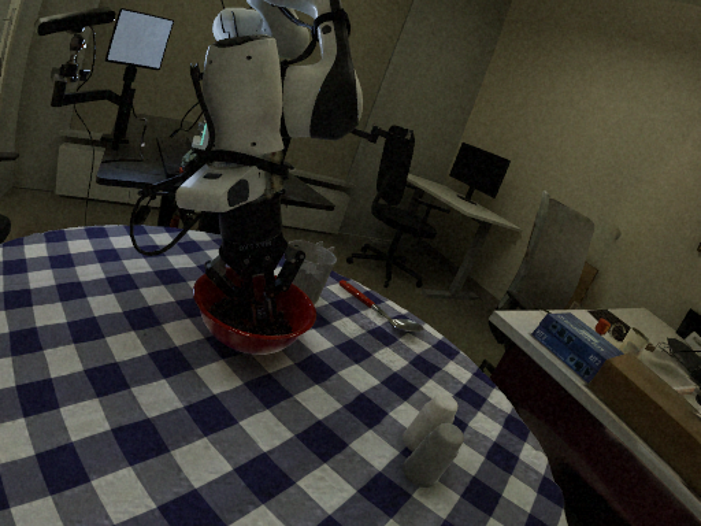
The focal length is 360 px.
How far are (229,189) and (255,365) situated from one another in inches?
8.54

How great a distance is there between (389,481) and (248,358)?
0.222 m

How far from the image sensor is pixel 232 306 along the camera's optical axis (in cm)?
48.6

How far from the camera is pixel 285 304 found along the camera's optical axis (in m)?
0.519

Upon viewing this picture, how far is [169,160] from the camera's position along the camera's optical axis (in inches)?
31.56

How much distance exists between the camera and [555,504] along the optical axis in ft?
1.082

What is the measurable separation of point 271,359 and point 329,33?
41.9 cm

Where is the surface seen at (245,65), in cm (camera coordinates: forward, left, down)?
(30.5, 10.1, -19.2)

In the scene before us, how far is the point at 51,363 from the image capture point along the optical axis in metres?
0.282

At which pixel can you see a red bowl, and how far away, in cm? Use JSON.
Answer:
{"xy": [293, 299], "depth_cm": 51.3}

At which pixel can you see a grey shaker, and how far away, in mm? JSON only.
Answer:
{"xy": [436, 465], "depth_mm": 313}

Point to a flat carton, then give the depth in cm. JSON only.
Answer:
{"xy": [652, 397], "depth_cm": 51.5}

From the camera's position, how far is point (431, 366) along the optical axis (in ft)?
1.792

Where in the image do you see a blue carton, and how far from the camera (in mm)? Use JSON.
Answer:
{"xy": [571, 329], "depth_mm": 739}

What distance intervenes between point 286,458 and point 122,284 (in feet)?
1.121

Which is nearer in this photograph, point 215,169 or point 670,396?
point 215,169

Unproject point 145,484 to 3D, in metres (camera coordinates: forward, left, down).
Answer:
(0.229, 0.171, 0.184)

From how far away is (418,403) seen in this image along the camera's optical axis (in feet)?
1.490

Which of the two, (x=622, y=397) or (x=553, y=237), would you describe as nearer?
(x=622, y=397)

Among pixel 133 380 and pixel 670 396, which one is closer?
pixel 133 380

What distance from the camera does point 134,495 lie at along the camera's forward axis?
0.215m
